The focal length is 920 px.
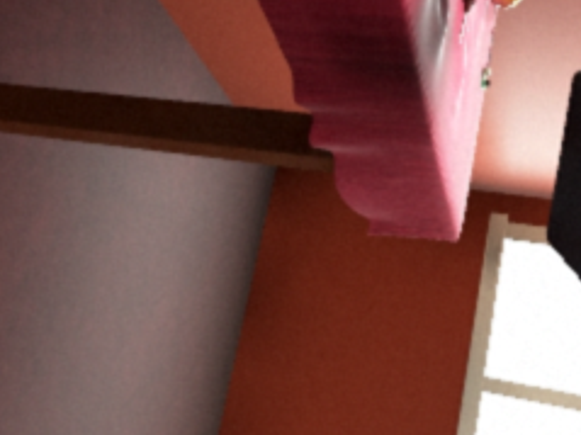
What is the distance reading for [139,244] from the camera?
78.05 inches

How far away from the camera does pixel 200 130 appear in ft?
3.070

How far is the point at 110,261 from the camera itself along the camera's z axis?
6.097ft

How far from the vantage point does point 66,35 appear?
1.571 meters

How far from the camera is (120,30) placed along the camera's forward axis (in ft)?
5.772

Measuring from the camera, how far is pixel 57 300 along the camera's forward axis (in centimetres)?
167.0

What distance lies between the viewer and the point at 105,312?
6.133 feet

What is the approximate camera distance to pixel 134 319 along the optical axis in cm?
201.2
